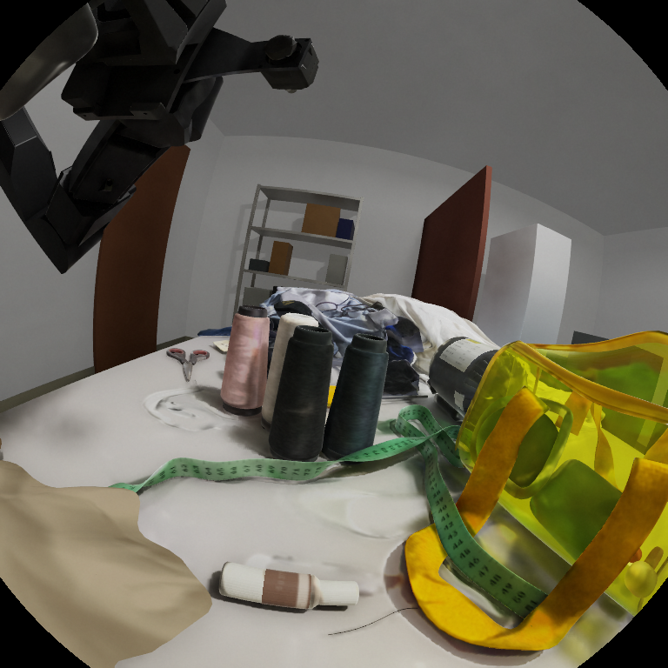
What's the range from the camera to the clear yellow bag at <561, 420>? (Unit: inches) A rough figure will do.
=> 6 inches
What's the range from the camera to the black thread cone at <294, 417>? (Unit: inches) A rough figure will do.
=> 9 inches
What's the range from the camera to the dark cloth at <403, 329>? (Unit: inches) A rough figure will do.
=> 23 inches
What's the range from the camera to the pink thread cone at <236, 388>? (Unit: inches) A rough figure will do.
=> 11 inches
What's the range from the camera to the green tape measure at <515, 596>? (Unit: inches) A rough figure will do.
=> 4 inches
